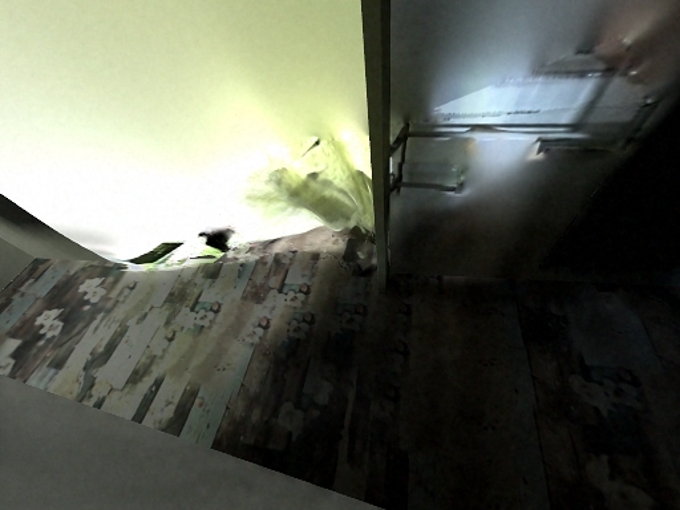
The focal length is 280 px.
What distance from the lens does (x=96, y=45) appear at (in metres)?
0.709

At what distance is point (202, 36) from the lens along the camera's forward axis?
70.5 cm

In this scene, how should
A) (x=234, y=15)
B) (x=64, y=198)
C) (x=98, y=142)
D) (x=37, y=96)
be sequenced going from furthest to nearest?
1. (x=64, y=198)
2. (x=98, y=142)
3. (x=37, y=96)
4. (x=234, y=15)

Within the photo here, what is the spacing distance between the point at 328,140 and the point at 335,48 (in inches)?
10.63

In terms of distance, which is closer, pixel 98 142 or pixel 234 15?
pixel 234 15

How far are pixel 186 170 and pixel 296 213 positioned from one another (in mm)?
484

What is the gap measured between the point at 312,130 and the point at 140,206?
0.906 metres

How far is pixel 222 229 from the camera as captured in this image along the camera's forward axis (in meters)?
1.455

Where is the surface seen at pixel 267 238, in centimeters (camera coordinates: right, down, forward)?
(-40.2, -9.2, 155.5)

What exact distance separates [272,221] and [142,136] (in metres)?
0.615

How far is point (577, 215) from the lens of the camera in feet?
3.148

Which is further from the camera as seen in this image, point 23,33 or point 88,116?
point 88,116

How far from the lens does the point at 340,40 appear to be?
2.017ft

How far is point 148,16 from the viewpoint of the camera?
674 mm

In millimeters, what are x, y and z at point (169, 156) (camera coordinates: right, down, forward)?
(-595, -345, 975)

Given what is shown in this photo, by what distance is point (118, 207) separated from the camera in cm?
124.7

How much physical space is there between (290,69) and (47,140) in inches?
36.55

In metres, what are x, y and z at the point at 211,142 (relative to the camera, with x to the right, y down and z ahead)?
(-0.433, -0.379, 0.946)

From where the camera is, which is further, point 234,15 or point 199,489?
point 234,15

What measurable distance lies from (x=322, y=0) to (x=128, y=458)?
1.019 m

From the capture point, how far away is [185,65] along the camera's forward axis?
2.520 ft

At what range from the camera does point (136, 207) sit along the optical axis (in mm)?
1248

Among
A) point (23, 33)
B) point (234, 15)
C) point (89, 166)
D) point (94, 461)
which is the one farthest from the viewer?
point (89, 166)
